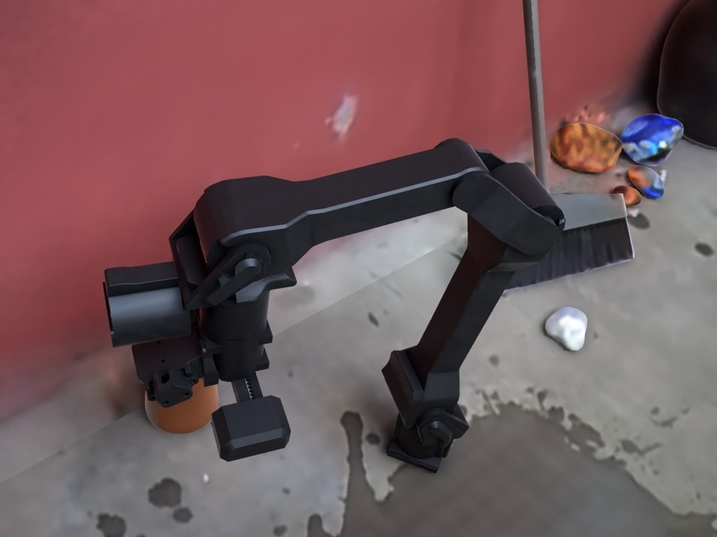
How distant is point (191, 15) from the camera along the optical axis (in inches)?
30.44

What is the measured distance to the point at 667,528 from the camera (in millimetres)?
916

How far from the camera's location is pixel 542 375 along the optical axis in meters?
1.05

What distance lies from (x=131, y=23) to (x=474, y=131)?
64.9 cm

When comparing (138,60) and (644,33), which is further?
(644,33)

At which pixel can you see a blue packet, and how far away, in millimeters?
[648,131], 1390 millimeters

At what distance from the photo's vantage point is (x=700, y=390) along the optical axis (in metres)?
1.07

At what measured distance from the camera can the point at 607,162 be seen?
4.502 feet

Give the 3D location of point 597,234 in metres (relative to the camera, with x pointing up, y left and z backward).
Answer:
(0.051, -0.362, -1.201)

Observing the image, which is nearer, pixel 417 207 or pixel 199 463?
pixel 417 207

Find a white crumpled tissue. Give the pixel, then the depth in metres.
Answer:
(573,321), 1.100 metres

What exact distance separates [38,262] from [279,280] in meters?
0.33

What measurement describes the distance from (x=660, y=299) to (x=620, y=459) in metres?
0.31

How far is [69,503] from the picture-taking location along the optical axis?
0.84 metres

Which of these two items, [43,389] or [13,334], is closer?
[13,334]

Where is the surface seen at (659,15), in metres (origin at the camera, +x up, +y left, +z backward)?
(0.462, -0.548, -1.446)

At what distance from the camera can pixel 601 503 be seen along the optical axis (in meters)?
0.93

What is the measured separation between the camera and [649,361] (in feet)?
3.60

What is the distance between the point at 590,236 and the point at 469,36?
0.35 meters
